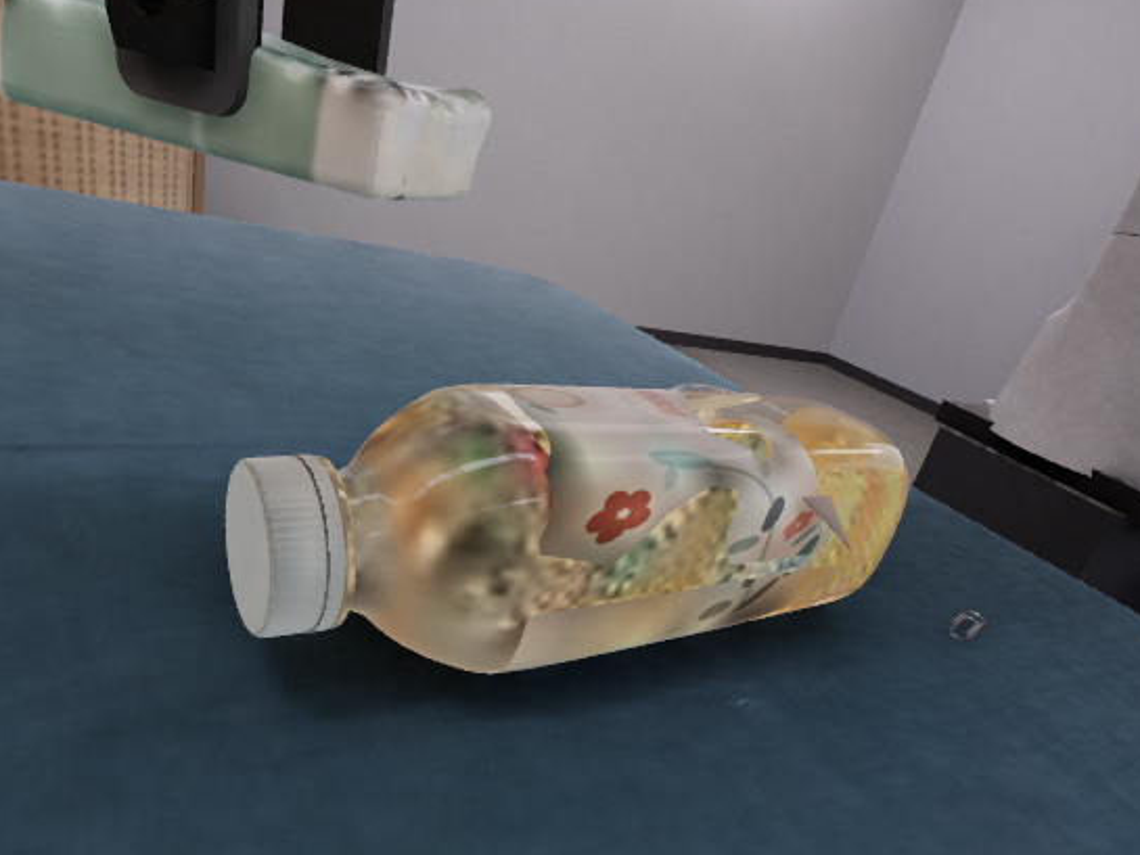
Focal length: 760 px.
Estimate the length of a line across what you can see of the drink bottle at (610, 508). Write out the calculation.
Actual span: about 6.5 cm
Endpoints: (610, 389), (610, 652)
Apparent span = 652 - 389 = 263 px
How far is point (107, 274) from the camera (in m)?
0.400
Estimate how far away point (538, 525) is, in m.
0.149
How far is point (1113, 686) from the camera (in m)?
0.251
